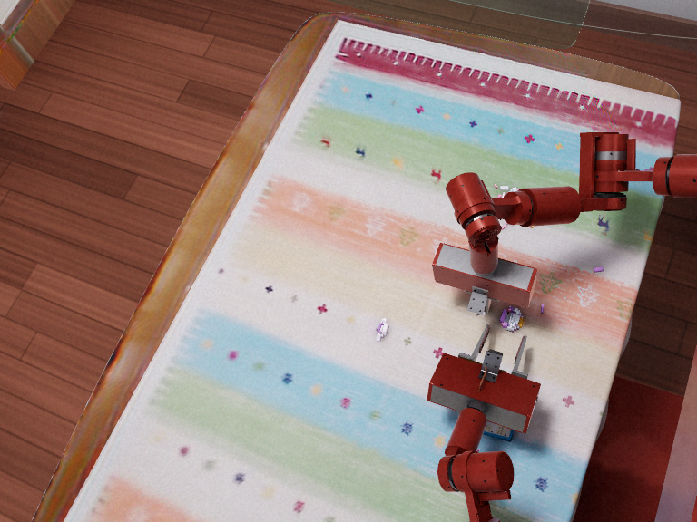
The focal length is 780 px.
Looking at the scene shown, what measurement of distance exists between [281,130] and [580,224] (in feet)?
2.112

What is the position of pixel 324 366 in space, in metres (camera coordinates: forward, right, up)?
(1.422, -0.044, -0.193)

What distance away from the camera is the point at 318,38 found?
1.742 m

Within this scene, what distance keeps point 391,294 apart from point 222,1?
1.814 m

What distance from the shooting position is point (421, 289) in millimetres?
1452

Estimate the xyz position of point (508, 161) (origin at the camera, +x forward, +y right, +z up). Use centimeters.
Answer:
(153.2, 31.6, 19.6)

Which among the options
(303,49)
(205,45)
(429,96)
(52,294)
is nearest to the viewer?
(429,96)

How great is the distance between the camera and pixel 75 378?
2.329 m

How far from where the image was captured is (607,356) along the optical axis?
4.408 feet

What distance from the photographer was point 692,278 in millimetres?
2140

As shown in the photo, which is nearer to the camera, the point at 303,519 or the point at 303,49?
the point at 303,519

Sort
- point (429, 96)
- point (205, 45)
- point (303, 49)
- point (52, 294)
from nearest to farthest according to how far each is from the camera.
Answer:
point (429, 96) → point (303, 49) → point (52, 294) → point (205, 45)

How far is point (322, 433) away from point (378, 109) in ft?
2.253

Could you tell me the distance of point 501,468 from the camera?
3.496 ft

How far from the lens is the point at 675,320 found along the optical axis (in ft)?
6.892

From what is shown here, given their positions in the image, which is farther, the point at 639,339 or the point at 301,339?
the point at 639,339

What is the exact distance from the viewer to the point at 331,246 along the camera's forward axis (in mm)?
1521

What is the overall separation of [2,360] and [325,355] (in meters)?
1.414

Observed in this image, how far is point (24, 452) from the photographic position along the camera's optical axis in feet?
7.410

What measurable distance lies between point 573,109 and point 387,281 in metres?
0.515

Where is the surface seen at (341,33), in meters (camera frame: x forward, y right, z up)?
(1.736, -0.015, 0.509)

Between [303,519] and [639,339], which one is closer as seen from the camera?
[303,519]
